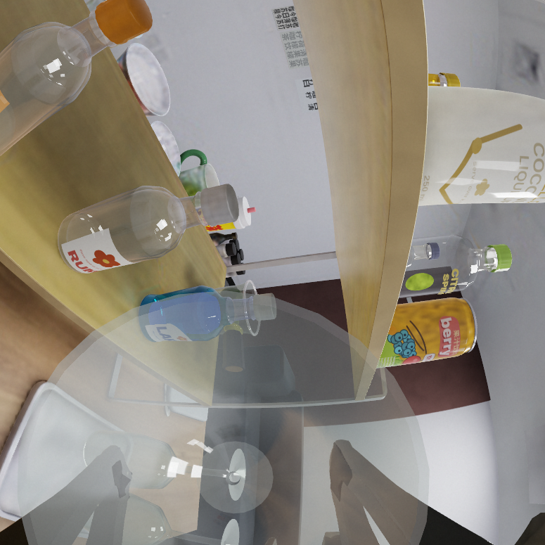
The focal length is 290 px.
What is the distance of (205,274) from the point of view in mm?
354

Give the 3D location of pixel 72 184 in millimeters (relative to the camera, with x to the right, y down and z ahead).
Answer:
(-124, -59, 150)

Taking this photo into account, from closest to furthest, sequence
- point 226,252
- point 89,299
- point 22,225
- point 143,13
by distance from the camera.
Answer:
point 143,13
point 22,225
point 89,299
point 226,252

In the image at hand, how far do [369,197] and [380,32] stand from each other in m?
0.072

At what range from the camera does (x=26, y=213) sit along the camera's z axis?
0.113 meters

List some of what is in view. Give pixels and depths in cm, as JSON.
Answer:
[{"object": "glass", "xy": [132, 470], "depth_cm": 7.7}, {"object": "clear bottle", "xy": [47, 50], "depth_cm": 5.7}]

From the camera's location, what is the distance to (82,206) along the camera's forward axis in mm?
158

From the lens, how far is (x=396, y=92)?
2.29 inches

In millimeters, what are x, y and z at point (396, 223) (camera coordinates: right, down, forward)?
(42, -17, 93)

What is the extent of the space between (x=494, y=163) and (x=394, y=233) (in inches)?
2.08

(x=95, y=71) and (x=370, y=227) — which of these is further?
(x=95, y=71)

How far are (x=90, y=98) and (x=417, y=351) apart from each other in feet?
1.096

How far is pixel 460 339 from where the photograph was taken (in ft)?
0.715

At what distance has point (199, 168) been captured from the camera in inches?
23.61

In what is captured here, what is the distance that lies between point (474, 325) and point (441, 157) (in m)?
0.197

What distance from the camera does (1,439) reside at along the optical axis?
0.163 m

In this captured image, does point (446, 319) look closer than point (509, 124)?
No

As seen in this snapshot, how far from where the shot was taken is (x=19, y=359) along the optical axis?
0.710 ft
